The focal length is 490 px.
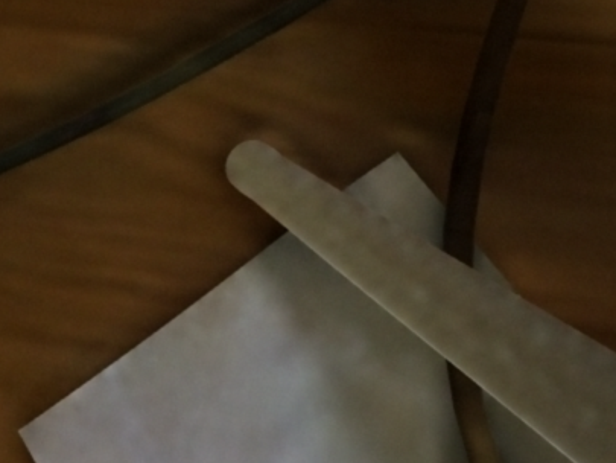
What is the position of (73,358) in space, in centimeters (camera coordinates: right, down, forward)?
(-8.3, 4.4, 17.0)

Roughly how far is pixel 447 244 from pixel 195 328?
87 mm

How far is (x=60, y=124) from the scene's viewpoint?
0.557 ft

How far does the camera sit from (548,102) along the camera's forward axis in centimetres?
18.3

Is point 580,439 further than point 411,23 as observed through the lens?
No

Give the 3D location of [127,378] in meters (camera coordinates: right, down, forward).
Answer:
(-0.060, 0.047, 0.161)

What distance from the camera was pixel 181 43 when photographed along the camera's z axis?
17.3 cm

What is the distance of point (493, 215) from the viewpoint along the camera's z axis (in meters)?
0.181

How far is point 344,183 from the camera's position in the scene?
17.7 centimetres

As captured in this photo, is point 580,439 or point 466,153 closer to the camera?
point 580,439

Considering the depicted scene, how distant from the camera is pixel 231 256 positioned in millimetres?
174

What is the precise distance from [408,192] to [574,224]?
56mm

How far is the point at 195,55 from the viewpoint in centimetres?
16.7

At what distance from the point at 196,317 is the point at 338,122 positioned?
0.084 meters

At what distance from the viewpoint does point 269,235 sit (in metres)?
0.175

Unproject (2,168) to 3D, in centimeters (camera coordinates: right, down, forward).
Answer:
(-11.2, -2.3, 16.2)

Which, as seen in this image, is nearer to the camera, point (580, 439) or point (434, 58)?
point (580, 439)

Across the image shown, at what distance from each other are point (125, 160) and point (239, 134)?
0.143 feet

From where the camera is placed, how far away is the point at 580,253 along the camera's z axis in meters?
0.183

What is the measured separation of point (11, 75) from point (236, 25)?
90mm

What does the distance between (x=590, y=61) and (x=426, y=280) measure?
5.22 inches
